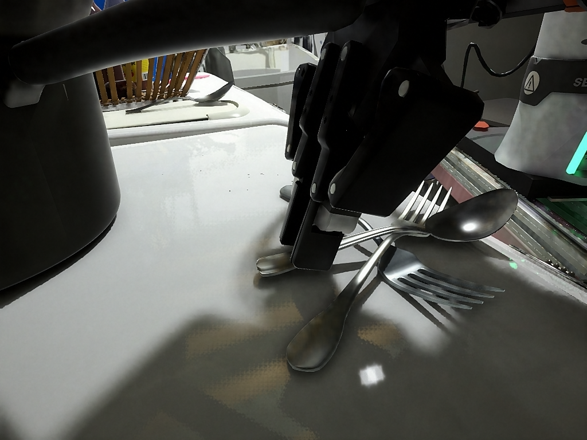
**Question:** If I'm looking through this camera, how far away is the spoon at (474,210)? [cm] Round it.
**Answer:** about 22cm

**Question:** what is distance of the fork at (406,266) to the camera
[cm] Round it.
**Answer:** about 19cm

**Question:** delta depth the wooden basket at (195,68) vs pixel (580,41)? [cm] Round it.
**Answer:** about 20cm

**Question:** Find the depth of pixel (527,355). [cm] Round it.
**Answer:** about 14cm

**Question:** Who is nearer to the camera, pixel (100,125) or pixel (114,20)?
**Answer:** pixel (114,20)

**Question:** In three-dimensional space, how far apart are pixel (100,125) and the fork at (406,266)? [cm] Round it.
**Answer:** about 21cm

